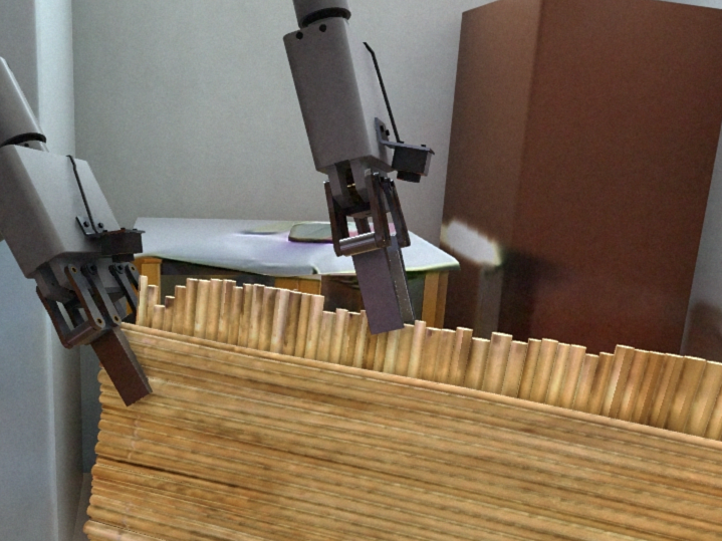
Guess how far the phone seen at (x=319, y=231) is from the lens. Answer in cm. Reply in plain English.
The depth is 157 centimeters.
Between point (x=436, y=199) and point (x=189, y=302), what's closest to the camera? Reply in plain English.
It's point (x=189, y=302).
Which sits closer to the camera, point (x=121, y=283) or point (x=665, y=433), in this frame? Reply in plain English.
That would be point (x=665, y=433).
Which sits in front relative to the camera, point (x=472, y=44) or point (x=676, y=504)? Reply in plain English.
point (x=676, y=504)
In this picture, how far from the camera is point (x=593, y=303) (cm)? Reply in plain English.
It's roughly 156 centimeters from the lens.
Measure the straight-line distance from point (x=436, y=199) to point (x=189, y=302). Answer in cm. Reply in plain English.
About 145 centimeters.
